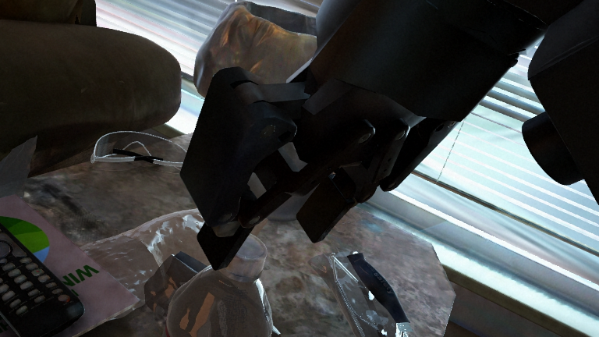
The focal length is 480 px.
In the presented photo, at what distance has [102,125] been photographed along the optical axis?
27.13 inches

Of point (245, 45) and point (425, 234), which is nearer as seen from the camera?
point (245, 45)

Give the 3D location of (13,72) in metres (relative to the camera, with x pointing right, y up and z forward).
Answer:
(-0.344, 0.116, 0.582)

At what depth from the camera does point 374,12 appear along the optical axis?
0.156m

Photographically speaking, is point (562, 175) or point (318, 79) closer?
point (562, 175)

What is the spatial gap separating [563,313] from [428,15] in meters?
0.838

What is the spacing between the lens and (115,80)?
2.356 feet

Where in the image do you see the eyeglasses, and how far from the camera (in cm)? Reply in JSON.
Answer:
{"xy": [108, 143], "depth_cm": 71.4}

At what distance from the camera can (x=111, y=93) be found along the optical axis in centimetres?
70.3

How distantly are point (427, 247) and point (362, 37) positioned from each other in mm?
669

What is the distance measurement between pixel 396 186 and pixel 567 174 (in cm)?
15.6

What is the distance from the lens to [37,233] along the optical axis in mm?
491

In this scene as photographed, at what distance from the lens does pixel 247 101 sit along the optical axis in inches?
6.20

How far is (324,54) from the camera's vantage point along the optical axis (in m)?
0.171

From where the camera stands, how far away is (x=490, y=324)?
89.0 cm

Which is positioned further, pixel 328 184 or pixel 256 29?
pixel 256 29

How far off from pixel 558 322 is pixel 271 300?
53.1 cm

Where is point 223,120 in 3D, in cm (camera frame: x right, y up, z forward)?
(-2.6, 1.6, 16.3)
